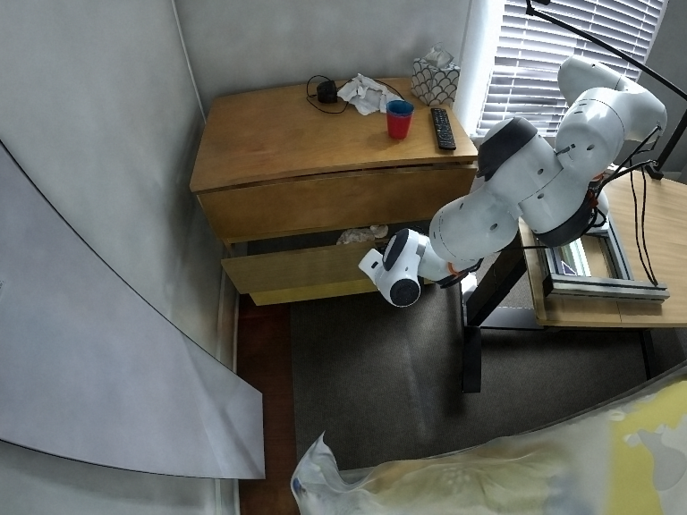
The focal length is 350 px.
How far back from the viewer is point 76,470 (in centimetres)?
37.3

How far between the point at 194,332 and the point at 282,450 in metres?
0.545

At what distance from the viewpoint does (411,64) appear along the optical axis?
117.1 centimetres

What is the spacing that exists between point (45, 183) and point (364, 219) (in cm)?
86.6

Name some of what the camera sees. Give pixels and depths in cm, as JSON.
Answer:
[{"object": "red cup", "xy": [395, 123], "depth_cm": 89.5}, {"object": "white tissue", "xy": [368, 105], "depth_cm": 103.8}, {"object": "patterned tissue box", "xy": [429, 71], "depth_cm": 95.9}, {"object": "black remote control", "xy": [440, 120], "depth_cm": 96.9}]

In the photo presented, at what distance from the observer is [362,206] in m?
1.033

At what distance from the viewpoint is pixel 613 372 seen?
1207 millimetres

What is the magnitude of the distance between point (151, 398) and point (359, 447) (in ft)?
2.670

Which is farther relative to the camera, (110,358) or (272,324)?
(272,324)

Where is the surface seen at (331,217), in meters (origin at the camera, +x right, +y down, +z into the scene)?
(-0.037, -0.121, 1.060)

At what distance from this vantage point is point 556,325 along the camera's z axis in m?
0.665

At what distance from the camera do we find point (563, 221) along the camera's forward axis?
0.442m

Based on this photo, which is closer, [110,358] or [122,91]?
[110,358]

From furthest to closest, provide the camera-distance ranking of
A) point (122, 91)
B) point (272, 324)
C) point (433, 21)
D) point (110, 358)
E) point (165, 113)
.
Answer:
1. point (272, 324)
2. point (433, 21)
3. point (165, 113)
4. point (122, 91)
5. point (110, 358)

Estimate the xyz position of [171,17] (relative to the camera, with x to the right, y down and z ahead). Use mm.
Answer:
(-552, -770, 847)

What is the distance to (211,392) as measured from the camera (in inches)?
33.51

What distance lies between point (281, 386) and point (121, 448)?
34.15 inches

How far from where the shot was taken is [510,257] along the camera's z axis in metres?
0.945
